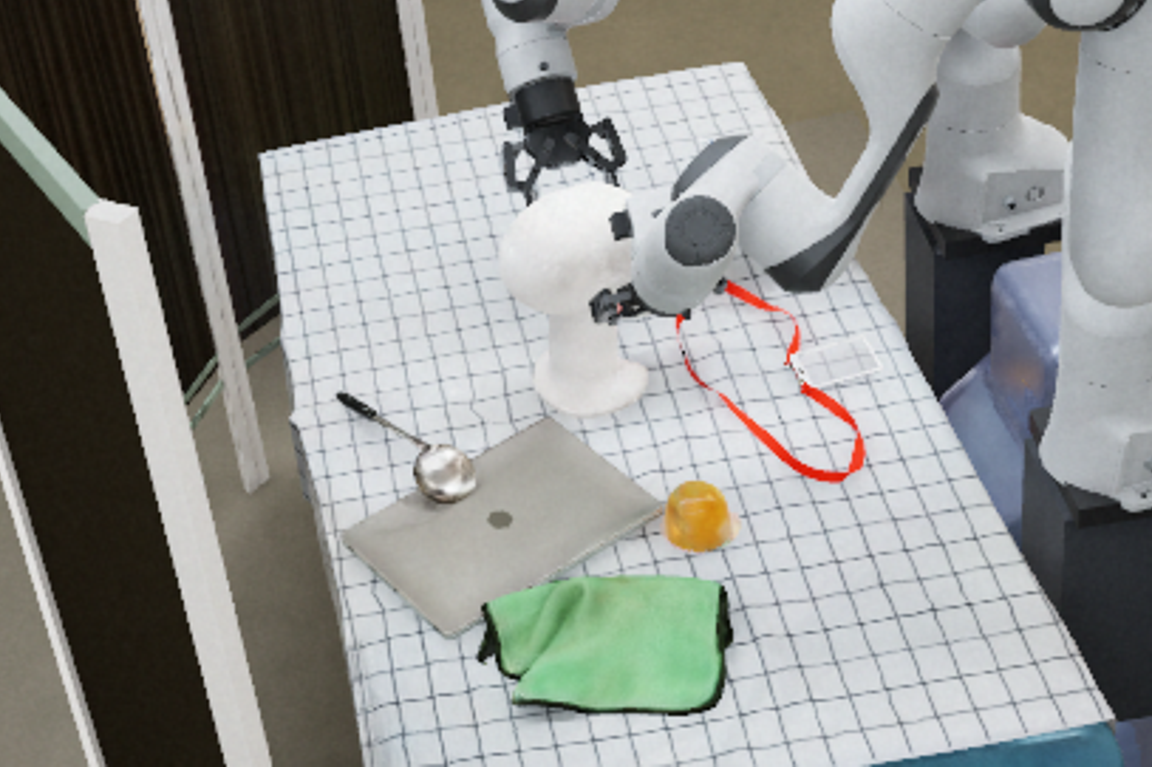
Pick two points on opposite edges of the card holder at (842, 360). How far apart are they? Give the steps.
Physical span ≈ 10.0 cm
Edge pixels: (795, 374), (874, 351)
Span in the image = √((874 - 795)² + (374 - 351)²) = 82 px
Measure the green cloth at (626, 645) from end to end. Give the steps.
Physical span ≈ 26.1 cm
Edge pixels: (481, 645), (730, 645)
Span in the image = 730 - 481 = 249 px
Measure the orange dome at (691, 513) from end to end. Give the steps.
Physical span ≈ 8.3 cm
Edge pixels: (670, 492), (724, 545)
Span in the image = √((724 - 670)² + (545 - 492)²) = 76 px
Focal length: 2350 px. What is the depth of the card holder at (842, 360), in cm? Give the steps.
Distance from the camera = focal length · physical span / span in the image = 2350 · 10.0 / 82 = 286.6 cm
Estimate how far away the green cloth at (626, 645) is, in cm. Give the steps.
Distance from the camera = focal length · physical span / span in the image = 2350 · 26.1 / 249 = 246.3 cm
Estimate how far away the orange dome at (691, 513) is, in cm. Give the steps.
Distance from the camera = focal length · physical span / span in the image = 2350 · 8.3 / 76 = 256.6 cm
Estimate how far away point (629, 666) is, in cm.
243.8
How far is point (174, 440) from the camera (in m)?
1.52
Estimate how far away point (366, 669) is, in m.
2.50
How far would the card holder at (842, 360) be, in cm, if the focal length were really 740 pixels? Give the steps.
Distance from the camera = focal length · physical span / span in the image = 740 · 10.0 / 82 = 90.2 cm
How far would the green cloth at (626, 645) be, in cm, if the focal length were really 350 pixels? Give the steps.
Distance from the camera = focal length · physical span / span in the image = 350 · 26.1 / 249 = 36.7 cm
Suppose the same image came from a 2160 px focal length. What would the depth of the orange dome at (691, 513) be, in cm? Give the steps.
Distance from the camera = focal length · physical span / span in the image = 2160 · 8.3 / 76 = 235.9 cm
